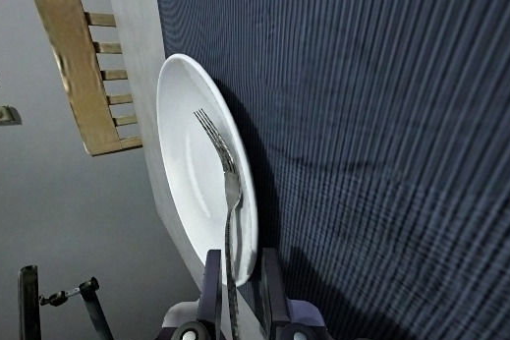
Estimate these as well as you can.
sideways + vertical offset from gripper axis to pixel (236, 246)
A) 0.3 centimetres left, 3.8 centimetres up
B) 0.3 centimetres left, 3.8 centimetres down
B
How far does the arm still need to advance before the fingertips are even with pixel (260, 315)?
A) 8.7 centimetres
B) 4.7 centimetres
B
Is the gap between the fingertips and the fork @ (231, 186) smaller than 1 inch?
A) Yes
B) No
B
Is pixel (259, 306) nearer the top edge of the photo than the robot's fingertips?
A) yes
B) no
B
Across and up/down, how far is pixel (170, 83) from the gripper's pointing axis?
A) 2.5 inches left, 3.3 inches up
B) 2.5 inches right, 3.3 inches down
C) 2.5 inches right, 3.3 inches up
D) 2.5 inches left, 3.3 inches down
A
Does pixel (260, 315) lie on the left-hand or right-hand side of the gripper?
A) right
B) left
A
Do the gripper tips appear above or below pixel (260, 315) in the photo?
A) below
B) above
B
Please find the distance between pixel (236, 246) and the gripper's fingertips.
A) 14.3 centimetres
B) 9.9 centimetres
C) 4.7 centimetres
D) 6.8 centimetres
D
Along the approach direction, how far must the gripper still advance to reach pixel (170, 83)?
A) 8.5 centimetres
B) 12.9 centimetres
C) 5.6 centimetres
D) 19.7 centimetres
B
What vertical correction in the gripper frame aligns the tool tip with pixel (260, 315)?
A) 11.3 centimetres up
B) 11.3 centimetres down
B
